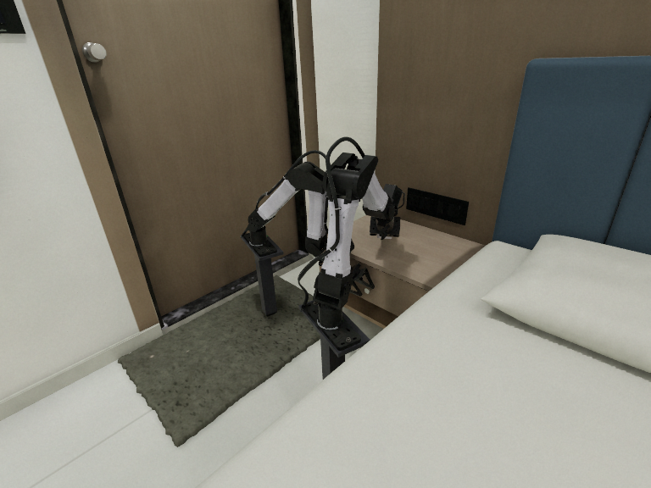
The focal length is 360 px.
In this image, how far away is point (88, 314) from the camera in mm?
1254

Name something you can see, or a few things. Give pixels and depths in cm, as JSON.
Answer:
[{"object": "speckled rug", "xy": [249, 352], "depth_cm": 135.2}, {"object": "pillow", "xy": [589, 302], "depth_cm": 74.0}, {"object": "black wall panel", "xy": [441, 209], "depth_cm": 140.7}]

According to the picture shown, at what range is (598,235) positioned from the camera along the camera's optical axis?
1026 mm

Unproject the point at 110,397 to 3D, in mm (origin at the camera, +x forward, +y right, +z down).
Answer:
(1213, -724, 518)

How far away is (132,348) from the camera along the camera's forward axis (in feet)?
4.592

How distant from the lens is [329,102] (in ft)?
5.426

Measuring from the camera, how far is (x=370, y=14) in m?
1.358

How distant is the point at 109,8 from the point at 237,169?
2.269 feet

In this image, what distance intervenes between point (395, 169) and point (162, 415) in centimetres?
122.7

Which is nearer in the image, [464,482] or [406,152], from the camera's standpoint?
[464,482]

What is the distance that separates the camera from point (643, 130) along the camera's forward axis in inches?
35.12

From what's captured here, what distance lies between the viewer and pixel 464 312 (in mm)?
868

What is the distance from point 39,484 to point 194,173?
1085mm

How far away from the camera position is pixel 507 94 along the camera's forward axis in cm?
111.5

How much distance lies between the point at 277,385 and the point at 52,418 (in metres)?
0.714

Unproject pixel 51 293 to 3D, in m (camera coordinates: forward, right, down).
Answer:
(1.153, -0.878, 0.159)

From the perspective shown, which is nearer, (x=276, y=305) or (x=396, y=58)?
(x=396, y=58)

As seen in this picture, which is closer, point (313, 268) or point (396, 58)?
point (396, 58)
